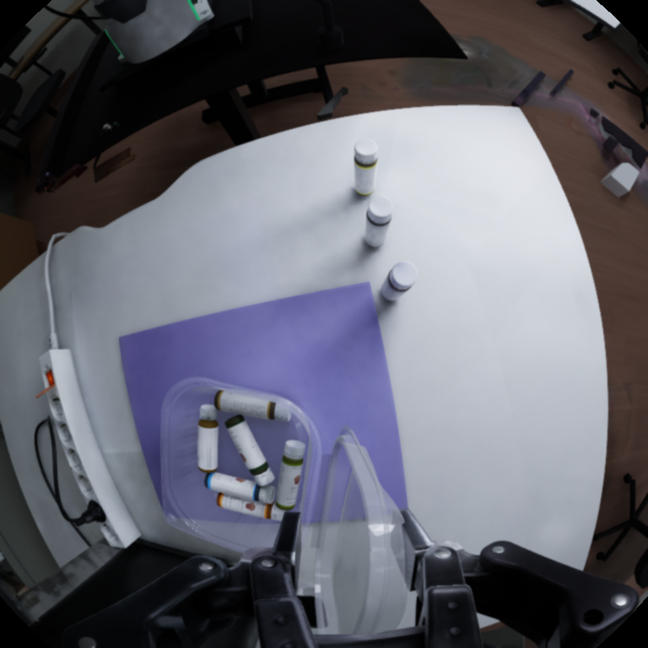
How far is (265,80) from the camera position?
1093 millimetres

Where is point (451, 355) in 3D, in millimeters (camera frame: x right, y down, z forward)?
(133, 33, 281)

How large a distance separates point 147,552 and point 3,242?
1.662 meters

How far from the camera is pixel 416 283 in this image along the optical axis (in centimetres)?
28.9

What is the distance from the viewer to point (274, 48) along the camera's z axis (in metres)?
0.307

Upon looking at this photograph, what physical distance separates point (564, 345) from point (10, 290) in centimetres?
99.9

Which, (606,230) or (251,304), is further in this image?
(606,230)

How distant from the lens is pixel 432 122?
29.3 cm

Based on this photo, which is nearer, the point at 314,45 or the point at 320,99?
the point at 314,45

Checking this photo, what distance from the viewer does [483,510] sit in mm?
266

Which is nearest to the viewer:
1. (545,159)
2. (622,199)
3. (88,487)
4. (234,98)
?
(545,159)

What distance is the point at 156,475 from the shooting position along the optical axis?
0.309 meters

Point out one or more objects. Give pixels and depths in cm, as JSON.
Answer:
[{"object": "white power strip", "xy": [78, 427], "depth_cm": 30.4}, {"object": "white bottle", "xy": [205, 466], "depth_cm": 27.6}, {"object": "food colouring bottle", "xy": [288, 483], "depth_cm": 26.5}]

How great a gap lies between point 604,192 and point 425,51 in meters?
1.426

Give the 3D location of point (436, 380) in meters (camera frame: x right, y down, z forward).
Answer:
(0.116, 0.059, 0.282)

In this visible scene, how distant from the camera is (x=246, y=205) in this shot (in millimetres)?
313

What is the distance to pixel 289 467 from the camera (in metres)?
0.266

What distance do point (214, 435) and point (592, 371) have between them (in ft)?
1.528
